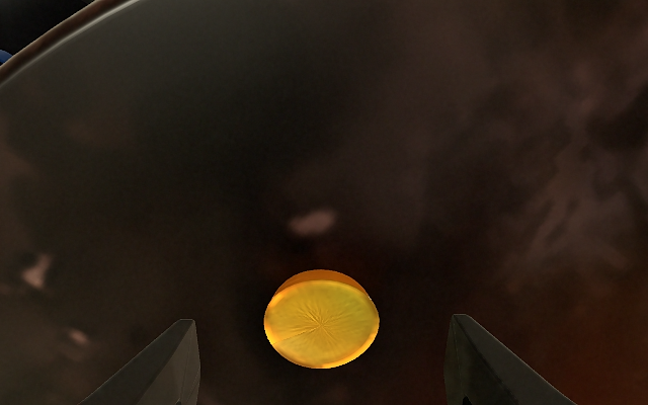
[request] Is the surface at (574, 315) within a radius of 3 inches around the gripper fingertips? Format: JSON
[reply] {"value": true}
[request] How far forward until the jaws are level with the surface at (143, 95)? (Unit: inches) Format: JSON
[reply] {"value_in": 0.7}
[request] Tool tip moves 2 inches along its heading. Still short of the surface at (243, 300) afterwards? Format: JSON
[reply] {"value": false}
[request] Which way should the end effector shift to line up with the surface at (143, 95), left or right? Format: JSON
[reply] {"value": "left"}
[request] lateral offset of the surface at (243, 300) from the gripper fingers? (Unit: inches) Format: JSON Use signs: + is right.
[reply] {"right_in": -0.7}
